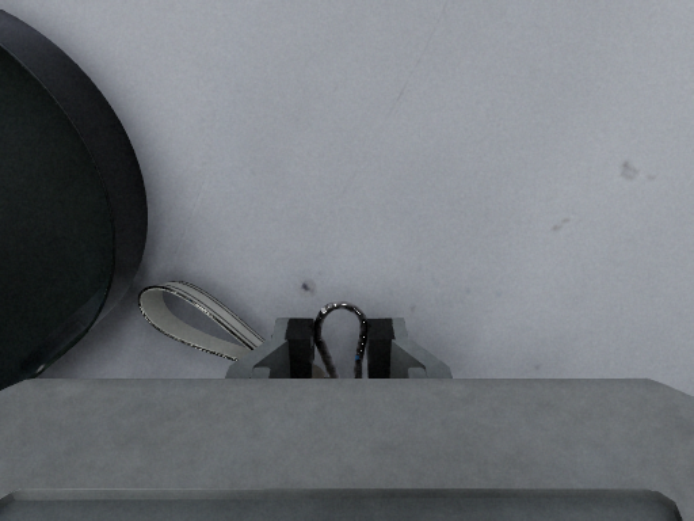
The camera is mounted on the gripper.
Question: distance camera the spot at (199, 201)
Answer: 0.198 meters

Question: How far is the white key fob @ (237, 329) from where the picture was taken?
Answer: 0.196 meters

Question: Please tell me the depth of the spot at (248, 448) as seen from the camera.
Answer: 0.110 meters

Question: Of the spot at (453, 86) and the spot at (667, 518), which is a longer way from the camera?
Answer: the spot at (453, 86)

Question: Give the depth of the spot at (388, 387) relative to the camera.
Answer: 0.128 meters

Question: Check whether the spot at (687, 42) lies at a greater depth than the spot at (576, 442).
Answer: yes

